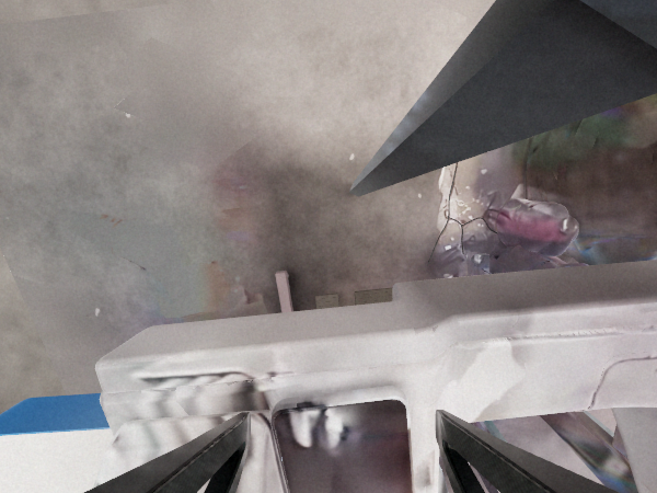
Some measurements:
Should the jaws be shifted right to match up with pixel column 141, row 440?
Nope
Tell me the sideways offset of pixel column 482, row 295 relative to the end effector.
Right by 99 millimetres
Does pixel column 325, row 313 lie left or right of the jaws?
Left
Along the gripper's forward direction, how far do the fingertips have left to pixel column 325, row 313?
46 millimetres
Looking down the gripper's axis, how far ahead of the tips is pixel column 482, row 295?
49 millimetres
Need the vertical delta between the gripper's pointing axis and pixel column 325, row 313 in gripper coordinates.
Up by 42 millimetres
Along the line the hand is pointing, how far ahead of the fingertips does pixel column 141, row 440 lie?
12 millimetres
